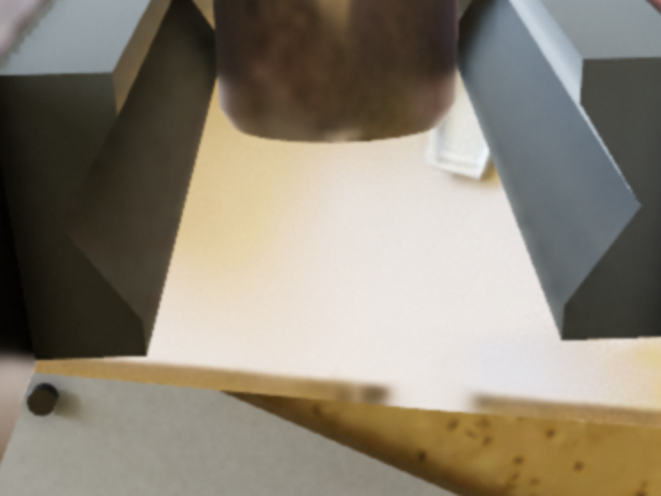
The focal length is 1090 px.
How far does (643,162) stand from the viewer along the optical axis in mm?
69

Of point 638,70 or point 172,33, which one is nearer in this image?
point 638,70

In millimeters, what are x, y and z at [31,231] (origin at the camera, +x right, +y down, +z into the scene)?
(-19, -1, 70)

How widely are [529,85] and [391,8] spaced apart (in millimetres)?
23

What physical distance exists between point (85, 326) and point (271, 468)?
58.3 cm

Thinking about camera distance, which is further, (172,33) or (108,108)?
(172,33)

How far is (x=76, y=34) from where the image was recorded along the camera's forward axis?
0.07 meters

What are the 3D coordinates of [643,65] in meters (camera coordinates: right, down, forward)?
(0.019, -0.011, 0.066)

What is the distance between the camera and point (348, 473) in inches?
25.44

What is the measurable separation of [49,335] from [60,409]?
575mm

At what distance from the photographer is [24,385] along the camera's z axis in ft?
0.23

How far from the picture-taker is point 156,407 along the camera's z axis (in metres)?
0.63

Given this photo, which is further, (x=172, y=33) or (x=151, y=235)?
(x=172, y=33)

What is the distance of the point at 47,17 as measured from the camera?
0.08 meters

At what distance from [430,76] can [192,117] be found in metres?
0.03

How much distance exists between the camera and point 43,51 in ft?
0.23

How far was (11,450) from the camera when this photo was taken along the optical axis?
631 mm

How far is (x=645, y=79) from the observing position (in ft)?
0.22

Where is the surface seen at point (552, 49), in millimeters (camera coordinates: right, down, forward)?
(15, -14, 74)

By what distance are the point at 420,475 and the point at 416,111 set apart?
556mm
